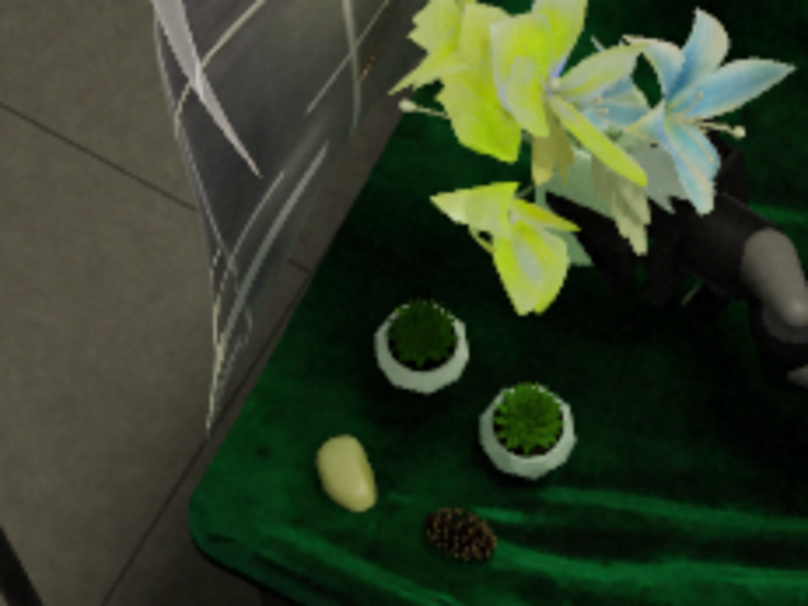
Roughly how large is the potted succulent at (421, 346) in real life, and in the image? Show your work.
True size ≈ 6.1 cm
Edges: (387, 374), (457, 318)
Size in pixels = √((457 − 387)² + (374 − 318)²) = 90 px
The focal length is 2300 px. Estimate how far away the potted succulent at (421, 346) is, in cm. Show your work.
Depth = focal length × true size / size in pixels = 2300 × 6.1 / 90 = 155.9 cm
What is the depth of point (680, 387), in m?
1.600
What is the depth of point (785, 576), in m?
1.551
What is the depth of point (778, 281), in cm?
143.2
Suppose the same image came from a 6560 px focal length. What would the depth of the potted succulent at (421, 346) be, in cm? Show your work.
Depth = focal length × true size / size in pixels = 6560 × 6.1 / 90 = 444.6 cm
